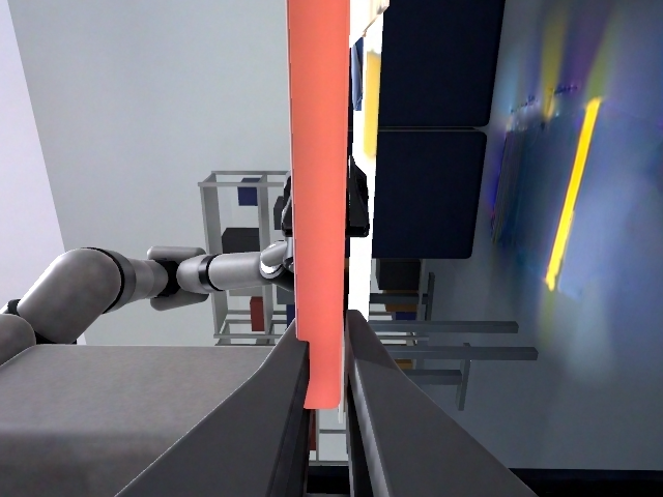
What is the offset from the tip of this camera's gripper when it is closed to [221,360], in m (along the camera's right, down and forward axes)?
(-0.103, 0.085, 0.307)

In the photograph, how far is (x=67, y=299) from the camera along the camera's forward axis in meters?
0.510

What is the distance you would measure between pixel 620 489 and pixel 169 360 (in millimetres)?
447

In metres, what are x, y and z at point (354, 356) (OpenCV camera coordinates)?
(0.004, 0.020, 0.082)

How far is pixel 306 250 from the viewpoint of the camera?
0.079 meters

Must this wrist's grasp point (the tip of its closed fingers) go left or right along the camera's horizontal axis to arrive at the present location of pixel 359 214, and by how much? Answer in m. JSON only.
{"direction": "right", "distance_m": 0.031}

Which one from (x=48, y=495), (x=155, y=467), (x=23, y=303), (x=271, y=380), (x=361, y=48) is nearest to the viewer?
(x=155, y=467)

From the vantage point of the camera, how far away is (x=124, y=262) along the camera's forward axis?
59.7cm

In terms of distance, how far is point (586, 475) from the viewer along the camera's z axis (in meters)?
0.442

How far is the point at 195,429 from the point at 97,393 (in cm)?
35.9

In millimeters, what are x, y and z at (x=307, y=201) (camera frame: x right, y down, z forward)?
(-4, -8, 75)

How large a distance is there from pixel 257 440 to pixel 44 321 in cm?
56.1

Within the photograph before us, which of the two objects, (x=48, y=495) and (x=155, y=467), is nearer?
(x=155, y=467)

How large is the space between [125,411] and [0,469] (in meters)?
0.085

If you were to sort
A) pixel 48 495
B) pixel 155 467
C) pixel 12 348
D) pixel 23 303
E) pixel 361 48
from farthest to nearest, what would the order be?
1. pixel 361 48
2. pixel 23 303
3. pixel 12 348
4. pixel 48 495
5. pixel 155 467

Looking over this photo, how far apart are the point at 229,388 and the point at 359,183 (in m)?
0.262

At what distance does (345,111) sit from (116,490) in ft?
1.124

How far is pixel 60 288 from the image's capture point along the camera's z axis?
508 mm

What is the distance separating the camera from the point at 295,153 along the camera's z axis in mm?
72

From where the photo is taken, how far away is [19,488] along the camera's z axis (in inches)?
12.22

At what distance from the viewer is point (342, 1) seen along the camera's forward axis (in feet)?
0.204

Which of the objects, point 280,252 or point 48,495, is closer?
point 48,495

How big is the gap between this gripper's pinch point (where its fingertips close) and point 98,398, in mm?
319

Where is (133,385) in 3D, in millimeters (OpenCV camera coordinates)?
(-166, 115, 373)

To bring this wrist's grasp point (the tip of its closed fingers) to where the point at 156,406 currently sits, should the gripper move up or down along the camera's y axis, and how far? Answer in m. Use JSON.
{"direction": "down", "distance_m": 0.102}

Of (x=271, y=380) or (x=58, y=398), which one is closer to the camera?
(x=271, y=380)

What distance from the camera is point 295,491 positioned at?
0.289 feet
